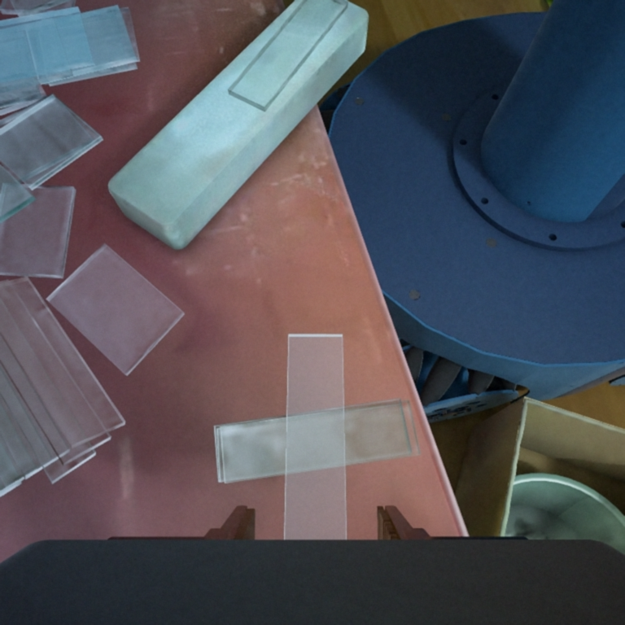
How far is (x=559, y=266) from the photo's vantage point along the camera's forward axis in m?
0.570

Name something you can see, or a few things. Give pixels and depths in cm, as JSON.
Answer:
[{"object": "pale block", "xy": [203, 157], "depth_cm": 27.4}, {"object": "clear plate", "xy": [4, 85], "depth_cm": 30.3}]

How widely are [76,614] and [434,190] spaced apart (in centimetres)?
59.5

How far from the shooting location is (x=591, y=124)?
457mm

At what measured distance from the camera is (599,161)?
0.488 metres

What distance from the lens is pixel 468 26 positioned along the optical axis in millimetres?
706

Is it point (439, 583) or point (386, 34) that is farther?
point (386, 34)

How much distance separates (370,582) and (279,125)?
0.262 m

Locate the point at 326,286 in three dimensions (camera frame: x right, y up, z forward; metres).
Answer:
(0.008, 0.015, 0.277)

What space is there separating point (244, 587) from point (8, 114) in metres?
0.345

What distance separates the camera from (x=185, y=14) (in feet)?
1.156

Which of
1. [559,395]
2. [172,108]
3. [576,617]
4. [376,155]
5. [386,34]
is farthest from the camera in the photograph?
[386,34]

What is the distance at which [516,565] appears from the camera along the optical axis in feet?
0.313

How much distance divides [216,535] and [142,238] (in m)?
0.193

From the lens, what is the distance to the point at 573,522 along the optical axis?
0.698 m

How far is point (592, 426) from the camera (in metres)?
0.548

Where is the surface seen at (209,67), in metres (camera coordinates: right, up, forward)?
(-0.069, 0.163, 0.334)

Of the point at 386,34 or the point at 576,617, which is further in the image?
the point at 386,34
